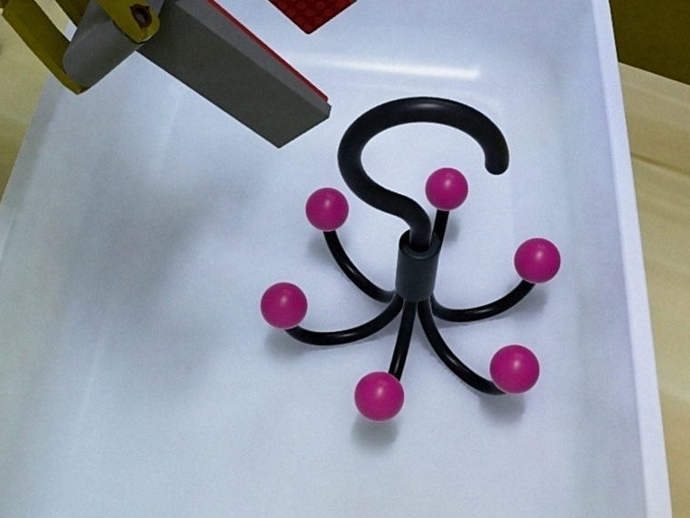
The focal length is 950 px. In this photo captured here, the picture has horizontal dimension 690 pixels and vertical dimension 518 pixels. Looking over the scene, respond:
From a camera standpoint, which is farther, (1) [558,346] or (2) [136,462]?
(1) [558,346]

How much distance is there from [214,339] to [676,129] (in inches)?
10.63

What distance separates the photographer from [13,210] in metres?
0.370

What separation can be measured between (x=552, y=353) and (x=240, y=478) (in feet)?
0.473

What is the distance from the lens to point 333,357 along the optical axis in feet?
1.376

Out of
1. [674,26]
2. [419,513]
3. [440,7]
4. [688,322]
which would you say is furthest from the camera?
[674,26]

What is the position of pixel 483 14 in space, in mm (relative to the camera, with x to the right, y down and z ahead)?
(73, -129, 510)

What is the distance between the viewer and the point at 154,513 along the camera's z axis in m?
0.375

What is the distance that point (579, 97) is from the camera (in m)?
0.453

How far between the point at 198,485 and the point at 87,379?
0.070 m

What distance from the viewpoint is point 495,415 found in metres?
0.403

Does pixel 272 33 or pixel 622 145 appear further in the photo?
pixel 272 33

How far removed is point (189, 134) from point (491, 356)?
19.8 centimetres

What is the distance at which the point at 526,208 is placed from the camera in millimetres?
470

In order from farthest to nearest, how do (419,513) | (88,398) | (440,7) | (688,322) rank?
(440,7)
(688,322)
(88,398)
(419,513)

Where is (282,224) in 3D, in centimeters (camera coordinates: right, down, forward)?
(-3.0, -1.7, 46.5)

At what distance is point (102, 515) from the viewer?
0.375 meters

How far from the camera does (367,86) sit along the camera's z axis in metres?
0.523

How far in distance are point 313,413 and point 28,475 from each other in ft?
0.384

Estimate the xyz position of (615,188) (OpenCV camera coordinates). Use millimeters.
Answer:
(108, -28, 382)

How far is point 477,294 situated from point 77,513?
0.652 ft

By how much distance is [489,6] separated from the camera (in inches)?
19.90

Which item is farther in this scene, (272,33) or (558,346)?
(272,33)
